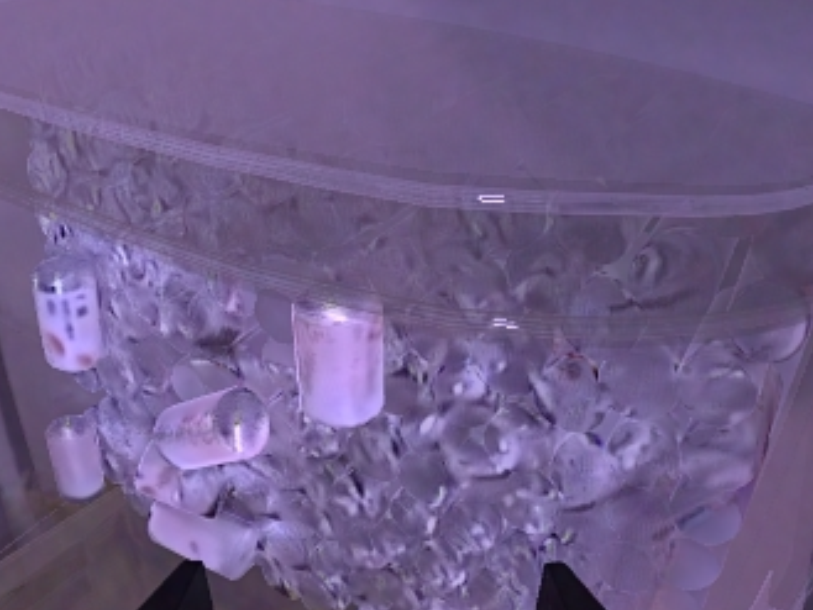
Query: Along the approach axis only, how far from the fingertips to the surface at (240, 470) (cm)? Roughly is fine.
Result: 14 cm
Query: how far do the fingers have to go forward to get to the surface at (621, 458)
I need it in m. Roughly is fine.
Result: 0.07 m
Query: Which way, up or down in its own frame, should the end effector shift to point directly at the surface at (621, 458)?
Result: down
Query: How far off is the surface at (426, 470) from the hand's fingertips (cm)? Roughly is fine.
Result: 12 cm
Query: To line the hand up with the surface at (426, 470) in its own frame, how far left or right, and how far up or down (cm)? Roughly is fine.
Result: 1 cm to the right; 6 cm down
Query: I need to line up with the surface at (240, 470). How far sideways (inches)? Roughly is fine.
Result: 2 in to the left
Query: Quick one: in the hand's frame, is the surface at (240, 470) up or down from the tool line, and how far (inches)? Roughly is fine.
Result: 4 in down
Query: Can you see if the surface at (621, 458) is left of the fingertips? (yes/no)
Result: no
